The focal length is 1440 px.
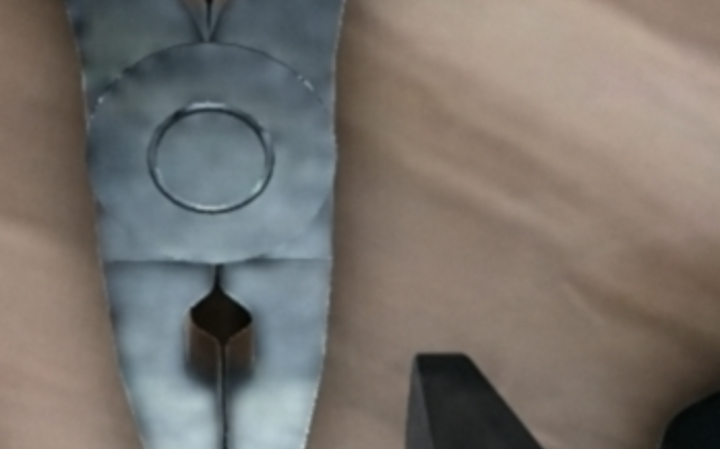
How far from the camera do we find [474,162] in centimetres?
13.2

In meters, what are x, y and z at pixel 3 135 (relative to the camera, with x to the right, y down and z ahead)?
(-0.032, -0.008, 0.127)

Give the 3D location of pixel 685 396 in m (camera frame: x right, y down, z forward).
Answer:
(0.032, 0.017, 0.148)

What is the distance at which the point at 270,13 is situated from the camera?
4.35 inches

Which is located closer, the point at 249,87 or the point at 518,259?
the point at 249,87

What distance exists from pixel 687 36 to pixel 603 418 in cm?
4.2

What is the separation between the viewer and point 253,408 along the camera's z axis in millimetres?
131

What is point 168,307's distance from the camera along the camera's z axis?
4.90 inches

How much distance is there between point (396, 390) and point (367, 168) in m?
0.026

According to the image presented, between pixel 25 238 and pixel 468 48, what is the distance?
45mm

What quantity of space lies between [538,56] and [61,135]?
43 millimetres

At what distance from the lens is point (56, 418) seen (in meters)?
0.145

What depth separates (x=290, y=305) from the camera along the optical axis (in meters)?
0.125

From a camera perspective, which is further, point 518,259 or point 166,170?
point 518,259

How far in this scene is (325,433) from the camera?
5.81 inches

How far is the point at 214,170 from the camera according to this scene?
0.383ft

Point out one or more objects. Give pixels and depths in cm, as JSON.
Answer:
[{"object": "needle nose pliers", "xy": [241, 123], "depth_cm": 11.5}]
